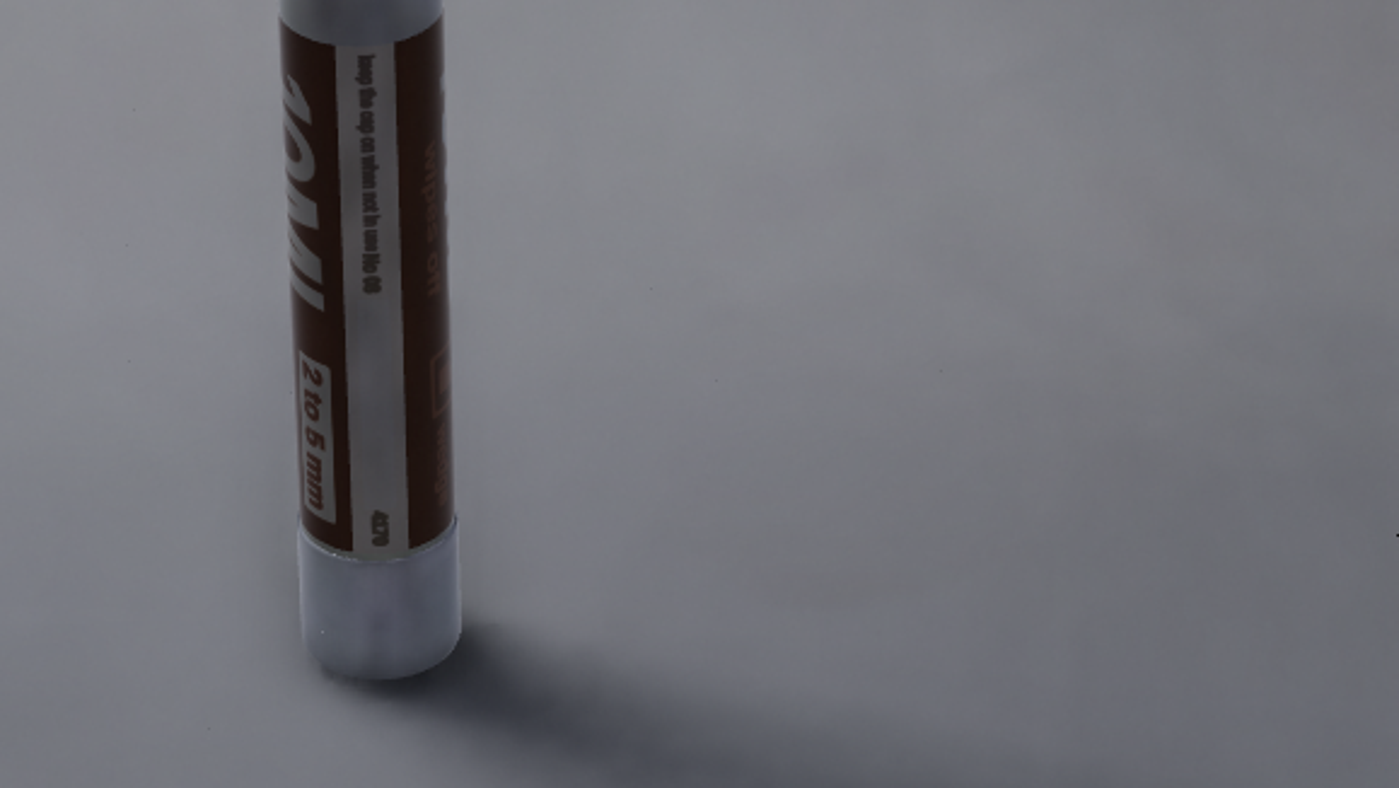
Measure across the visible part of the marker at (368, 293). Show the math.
True size ≈ 1.7 cm
Edge pixels: (289, 296), (451, 291)
Size in the image = √((451 − 289)² + (296 − 291)²) = 162 px
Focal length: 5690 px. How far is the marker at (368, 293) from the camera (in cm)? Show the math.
Depth = focal length × true size ÷ size in the image = 5690 × 1.7 ÷ 162 = 59.7 cm
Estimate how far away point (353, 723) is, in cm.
62.3
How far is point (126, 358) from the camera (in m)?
0.683
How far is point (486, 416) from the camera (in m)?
0.673
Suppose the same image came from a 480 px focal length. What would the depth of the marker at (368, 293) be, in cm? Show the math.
Depth = focal length × true size ÷ size in the image = 480 × 1.7 ÷ 162 = 5.0 cm
